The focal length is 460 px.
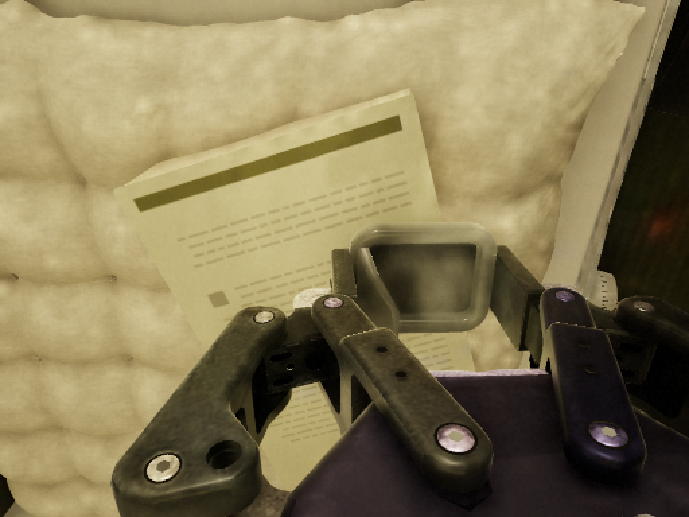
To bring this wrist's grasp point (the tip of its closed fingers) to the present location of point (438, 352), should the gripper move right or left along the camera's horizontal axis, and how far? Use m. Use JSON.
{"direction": "right", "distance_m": 0.023}

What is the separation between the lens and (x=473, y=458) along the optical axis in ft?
0.23

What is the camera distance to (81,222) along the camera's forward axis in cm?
26.2

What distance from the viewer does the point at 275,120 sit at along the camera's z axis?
0.709 feet

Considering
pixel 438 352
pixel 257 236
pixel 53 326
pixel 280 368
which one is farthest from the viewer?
pixel 53 326

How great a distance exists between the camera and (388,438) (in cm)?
8.4

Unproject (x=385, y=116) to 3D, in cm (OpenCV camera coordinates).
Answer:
(1.7, -5.8, 18.8)

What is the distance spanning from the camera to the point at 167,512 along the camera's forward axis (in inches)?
2.85

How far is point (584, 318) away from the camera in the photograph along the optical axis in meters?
0.12

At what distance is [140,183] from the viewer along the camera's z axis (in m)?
0.20

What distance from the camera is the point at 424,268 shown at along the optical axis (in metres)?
0.17

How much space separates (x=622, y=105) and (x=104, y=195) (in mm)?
293

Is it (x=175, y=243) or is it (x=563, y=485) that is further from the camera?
(x=175, y=243)

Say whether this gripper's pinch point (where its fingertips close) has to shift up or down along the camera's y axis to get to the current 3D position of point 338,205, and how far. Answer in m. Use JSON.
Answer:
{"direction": "up", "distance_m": 0.028}

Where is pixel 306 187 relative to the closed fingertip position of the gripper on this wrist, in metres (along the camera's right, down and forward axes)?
(-0.045, -0.035, 0.027)

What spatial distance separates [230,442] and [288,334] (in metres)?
0.04

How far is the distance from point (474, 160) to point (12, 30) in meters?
0.24

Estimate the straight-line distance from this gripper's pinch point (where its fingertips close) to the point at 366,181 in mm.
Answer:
50

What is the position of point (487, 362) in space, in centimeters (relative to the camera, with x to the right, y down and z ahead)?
(8.3, 6.0, 26.5)

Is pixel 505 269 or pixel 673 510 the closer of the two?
pixel 673 510

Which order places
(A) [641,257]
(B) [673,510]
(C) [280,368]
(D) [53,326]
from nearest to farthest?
(B) [673,510] → (C) [280,368] → (D) [53,326] → (A) [641,257]

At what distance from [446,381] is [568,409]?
0.03 m

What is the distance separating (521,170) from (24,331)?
317 millimetres

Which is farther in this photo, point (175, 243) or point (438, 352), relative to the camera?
point (438, 352)

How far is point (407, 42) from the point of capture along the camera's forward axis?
0.20 metres

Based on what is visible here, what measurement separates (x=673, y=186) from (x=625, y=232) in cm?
13.5

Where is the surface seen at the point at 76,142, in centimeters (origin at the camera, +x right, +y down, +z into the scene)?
(-13.3, -5.8, 22.6)
